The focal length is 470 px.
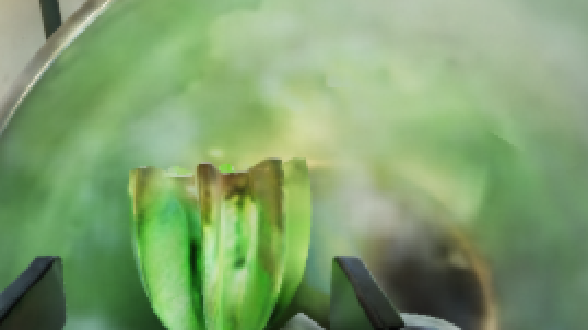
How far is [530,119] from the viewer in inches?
5.43

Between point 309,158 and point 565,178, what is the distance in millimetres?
78

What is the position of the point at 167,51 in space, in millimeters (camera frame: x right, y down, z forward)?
(-43, -38, 149)

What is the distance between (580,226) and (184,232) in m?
0.11

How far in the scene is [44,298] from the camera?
0.11m

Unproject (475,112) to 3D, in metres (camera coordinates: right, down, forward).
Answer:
(0.052, -0.016, 0.148)

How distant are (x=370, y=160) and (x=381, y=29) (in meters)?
0.05

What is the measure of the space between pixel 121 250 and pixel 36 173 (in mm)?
43

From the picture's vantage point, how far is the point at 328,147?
0.18 metres

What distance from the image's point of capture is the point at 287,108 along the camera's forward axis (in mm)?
172

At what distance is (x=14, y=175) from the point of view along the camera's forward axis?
13.4 cm

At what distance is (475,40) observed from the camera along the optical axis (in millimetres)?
135

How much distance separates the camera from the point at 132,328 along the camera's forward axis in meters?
0.16

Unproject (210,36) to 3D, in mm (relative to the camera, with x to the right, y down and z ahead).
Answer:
(-29, -43, 151)

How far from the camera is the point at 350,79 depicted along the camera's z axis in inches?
6.39

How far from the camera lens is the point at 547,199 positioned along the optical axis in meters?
0.14
